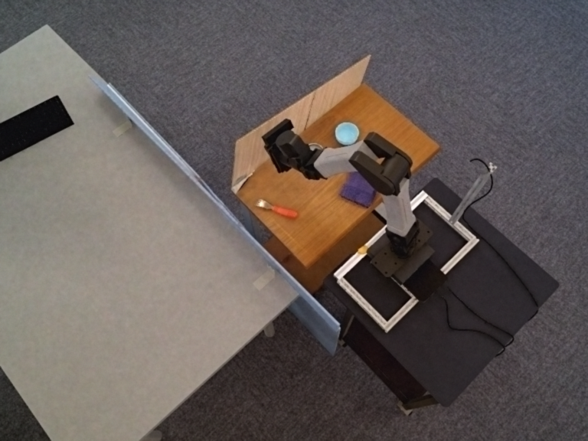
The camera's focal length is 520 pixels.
**How far is the red fork at (267, 206) from where the picture was taken (cm)? Leave out the unit.**
161

**When you look at this photo, can you tell me which of the two, the light blue bowl at (349, 135) or the spot at pixel (410, 109), is positioned farther away from the camera that took it?**
spot at pixel (410, 109)

**Tell me how far into the scene the spot at pixel (414, 440) sits, measured from the camera. In cm, please. Leave out the unit.**
202

